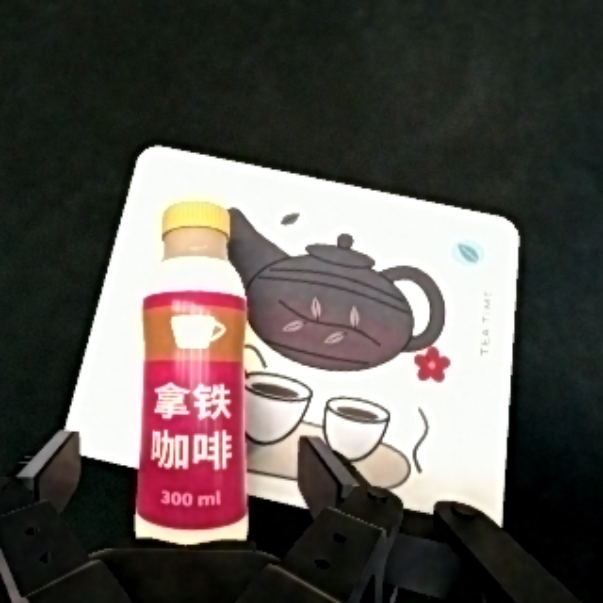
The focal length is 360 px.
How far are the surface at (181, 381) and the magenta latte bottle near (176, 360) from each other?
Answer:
1.0 centimetres.
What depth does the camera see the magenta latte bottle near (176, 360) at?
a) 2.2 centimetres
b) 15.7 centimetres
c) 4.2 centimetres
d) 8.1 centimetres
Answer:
b
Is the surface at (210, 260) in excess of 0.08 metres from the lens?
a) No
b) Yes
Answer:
b
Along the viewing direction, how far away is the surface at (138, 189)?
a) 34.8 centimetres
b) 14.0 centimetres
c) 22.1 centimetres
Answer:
c
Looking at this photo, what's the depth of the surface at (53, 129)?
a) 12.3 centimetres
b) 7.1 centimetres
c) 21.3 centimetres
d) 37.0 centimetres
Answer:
c
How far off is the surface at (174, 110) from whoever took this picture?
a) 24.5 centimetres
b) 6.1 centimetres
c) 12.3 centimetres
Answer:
a
